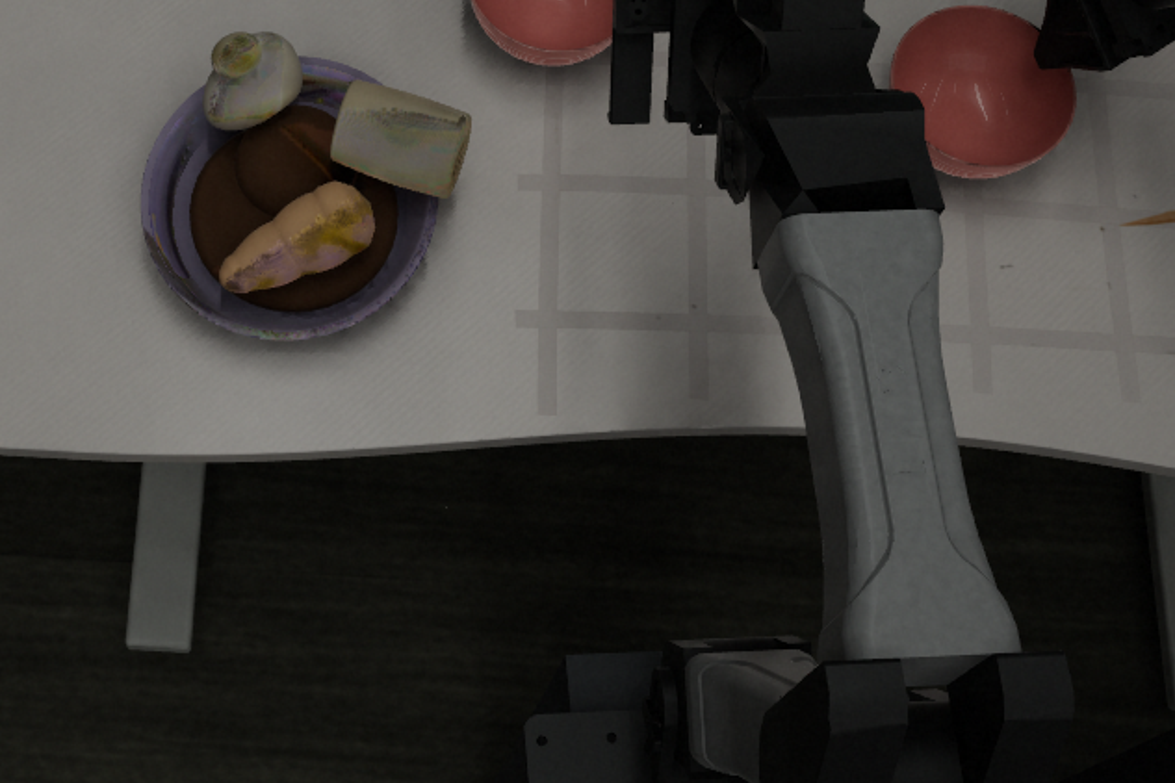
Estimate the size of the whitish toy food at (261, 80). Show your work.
True size ~ 6.0 cm
Endpoints: (207, 80), (302, 80)
Apparent size = 302 - 207 = 95 px
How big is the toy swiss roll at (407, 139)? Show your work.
True size ~ 8.2 cm
Endpoints: (337, 116), (463, 159)
Apparent size = sqrt((463 - 337)**2 + (159 - 116)**2) = 133 px
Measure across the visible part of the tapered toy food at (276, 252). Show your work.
True size ~ 10.2 cm
Endpoints: (220, 283), (369, 204)
Apparent size = sqrt((369 - 220)**2 + (283 - 204)**2) = 169 px
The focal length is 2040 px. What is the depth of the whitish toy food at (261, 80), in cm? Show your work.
Distance = focal length * true size / apparent size = 2040 * 6.0 / 95 = 128.8 cm
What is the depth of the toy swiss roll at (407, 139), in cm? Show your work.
Distance = focal length * true size / apparent size = 2040 * 8.2 / 133 = 125.8 cm
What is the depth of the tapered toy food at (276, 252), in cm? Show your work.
Distance = focal length * true size / apparent size = 2040 * 10.2 / 169 = 123.1 cm
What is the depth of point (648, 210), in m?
1.309
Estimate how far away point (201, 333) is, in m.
1.271
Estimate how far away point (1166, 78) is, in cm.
135.4
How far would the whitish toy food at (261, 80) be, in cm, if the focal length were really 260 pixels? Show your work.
Distance = focal length * true size / apparent size = 260 * 6.0 / 95 = 16.4 cm
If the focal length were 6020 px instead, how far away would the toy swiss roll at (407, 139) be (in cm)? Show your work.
Distance = focal length * true size / apparent size = 6020 * 8.2 / 133 = 371.2 cm
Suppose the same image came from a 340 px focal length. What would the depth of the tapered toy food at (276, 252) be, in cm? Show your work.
Distance = focal length * true size / apparent size = 340 * 10.2 / 169 = 20.5 cm
